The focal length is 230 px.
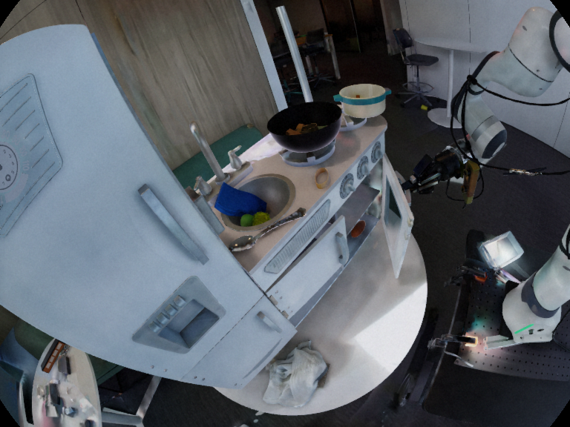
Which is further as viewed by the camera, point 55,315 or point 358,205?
point 358,205

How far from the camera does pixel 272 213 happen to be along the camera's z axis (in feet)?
1.747

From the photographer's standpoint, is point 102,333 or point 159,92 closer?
point 102,333

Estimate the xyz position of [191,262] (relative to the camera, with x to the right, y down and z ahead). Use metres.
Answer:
(-0.120, 0.064, 0.282)

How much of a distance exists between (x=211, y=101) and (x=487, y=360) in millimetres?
1950

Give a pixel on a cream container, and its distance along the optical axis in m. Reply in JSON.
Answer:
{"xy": [375, 101], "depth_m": 0.503}

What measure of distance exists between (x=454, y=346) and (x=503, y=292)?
23.1 cm

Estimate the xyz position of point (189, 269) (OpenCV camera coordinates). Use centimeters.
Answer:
(-12.4, 7.3, 28.2)

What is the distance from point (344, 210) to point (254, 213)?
0.323 meters

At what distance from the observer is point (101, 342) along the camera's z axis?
0.205m

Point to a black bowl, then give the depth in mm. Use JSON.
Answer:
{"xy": [278, 127], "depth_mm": 548}

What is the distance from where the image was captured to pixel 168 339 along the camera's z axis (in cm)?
28.9

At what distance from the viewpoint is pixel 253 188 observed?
1.780 feet

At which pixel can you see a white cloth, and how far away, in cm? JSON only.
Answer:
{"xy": [284, 389], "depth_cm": 54.4}

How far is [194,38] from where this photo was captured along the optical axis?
1174 millimetres

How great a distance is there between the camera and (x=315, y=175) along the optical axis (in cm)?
48.5

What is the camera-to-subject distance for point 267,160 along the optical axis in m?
0.574

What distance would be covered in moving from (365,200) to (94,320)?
723 millimetres

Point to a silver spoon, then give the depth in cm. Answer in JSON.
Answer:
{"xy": [237, 247], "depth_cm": 40.1}

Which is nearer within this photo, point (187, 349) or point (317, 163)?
point (187, 349)

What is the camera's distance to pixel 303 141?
44.8 cm
